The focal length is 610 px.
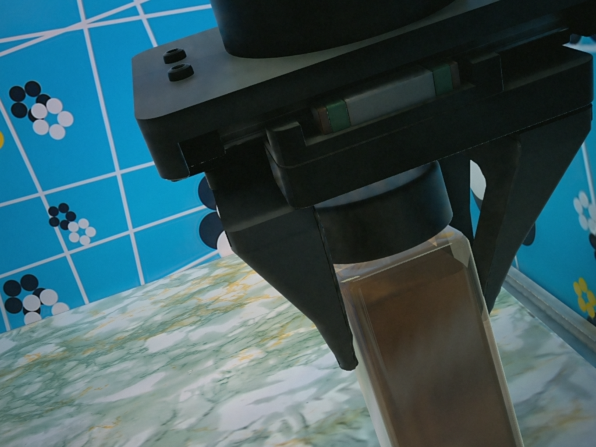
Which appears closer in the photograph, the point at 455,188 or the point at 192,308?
the point at 455,188

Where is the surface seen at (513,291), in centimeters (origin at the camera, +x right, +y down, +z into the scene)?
(20.4, 6.4, 57.4)

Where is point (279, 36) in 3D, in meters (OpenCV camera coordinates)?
(-0.004, -0.037, 0.121)

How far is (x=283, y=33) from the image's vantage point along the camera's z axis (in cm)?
12.0

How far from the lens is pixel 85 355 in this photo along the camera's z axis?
65.1cm

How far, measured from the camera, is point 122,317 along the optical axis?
0.730m

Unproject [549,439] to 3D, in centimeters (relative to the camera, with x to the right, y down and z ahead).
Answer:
(13.3, 11.4, 32.0)

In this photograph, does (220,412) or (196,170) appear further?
(220,412)

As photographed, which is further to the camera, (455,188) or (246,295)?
(246,295)

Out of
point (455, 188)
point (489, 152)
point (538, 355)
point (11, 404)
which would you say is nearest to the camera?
point (489, 152)

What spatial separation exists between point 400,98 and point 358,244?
52 mm

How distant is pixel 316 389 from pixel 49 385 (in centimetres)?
31.2

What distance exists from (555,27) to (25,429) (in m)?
0.545

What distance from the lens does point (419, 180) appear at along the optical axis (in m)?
0.161

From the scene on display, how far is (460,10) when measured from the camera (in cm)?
11.8

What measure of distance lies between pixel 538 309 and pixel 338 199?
16.60 inches

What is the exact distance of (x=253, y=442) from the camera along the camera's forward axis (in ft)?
1.326

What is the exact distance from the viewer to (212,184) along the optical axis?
0.467 feet

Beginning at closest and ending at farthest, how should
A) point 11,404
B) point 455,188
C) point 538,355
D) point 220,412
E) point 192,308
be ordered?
point 455,188 → point 538,355 → point 220,412 → point 11,404 → point 192,308

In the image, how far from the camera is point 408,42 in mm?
116

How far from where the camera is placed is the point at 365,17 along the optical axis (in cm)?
11.6

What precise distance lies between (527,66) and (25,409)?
0.574 m

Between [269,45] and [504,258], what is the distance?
0.086 m
